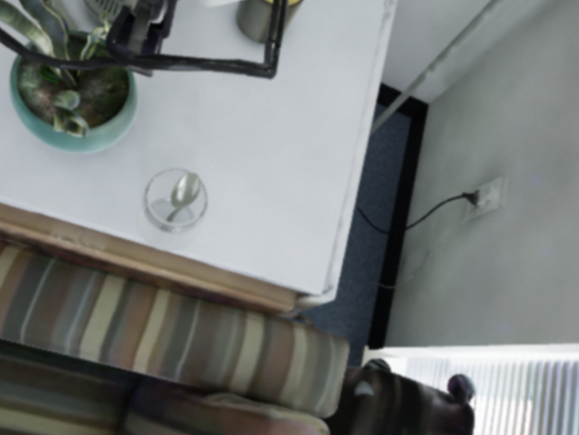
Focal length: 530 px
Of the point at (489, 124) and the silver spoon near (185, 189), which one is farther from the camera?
point at (489, 124)
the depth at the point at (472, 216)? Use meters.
1.17
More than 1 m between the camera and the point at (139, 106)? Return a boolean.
False
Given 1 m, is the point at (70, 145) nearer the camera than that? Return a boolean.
True
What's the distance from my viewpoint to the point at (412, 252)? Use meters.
1.41
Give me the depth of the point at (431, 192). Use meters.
1.41
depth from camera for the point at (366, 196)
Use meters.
1.59
